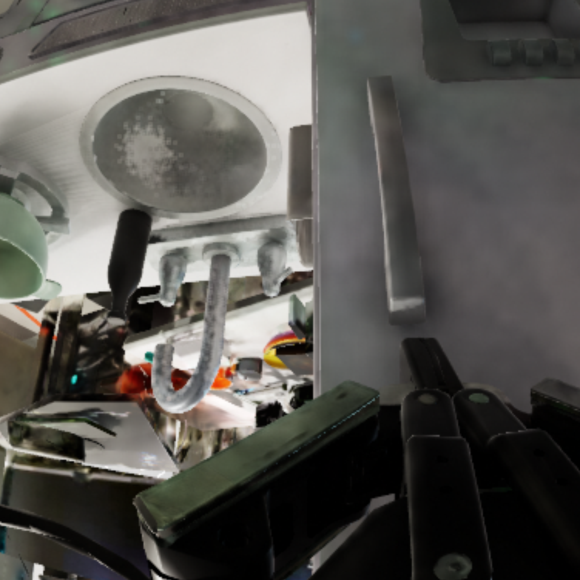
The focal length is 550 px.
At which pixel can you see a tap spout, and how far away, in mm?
[212,337], 469 mm

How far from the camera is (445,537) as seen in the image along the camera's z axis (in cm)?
7.3

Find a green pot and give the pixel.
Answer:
(22, 272)

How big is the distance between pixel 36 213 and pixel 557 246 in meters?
0.457

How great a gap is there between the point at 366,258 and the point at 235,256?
1.015 feet

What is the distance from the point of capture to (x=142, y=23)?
35.2 centimetres

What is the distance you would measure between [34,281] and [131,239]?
0.102 m

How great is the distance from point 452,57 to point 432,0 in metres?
0.063

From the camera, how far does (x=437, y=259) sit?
213 mm

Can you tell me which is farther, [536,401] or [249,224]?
[249,224]

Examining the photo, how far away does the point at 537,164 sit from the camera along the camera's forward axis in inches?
8.98

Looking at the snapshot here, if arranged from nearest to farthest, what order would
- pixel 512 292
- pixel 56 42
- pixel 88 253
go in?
1. pixel 512 292
2. pixel 56 42
3. pixel 88 253

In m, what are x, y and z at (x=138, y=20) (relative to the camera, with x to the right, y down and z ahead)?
(-0.107, -0.192, 0.353)

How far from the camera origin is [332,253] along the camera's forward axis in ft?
0.735

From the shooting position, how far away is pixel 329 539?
0.378 ft

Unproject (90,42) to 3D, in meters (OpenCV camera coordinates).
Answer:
(-0.146, -0.183, 0.362)

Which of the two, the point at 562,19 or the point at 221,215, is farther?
the point at 221,215

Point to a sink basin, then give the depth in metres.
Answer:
(192, 133), 0.480 metres

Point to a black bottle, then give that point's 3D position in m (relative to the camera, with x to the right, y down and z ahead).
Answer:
(131, 239), at (-0.138, -0.045, 0.470)

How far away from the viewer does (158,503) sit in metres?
0.083

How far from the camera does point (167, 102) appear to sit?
449mm
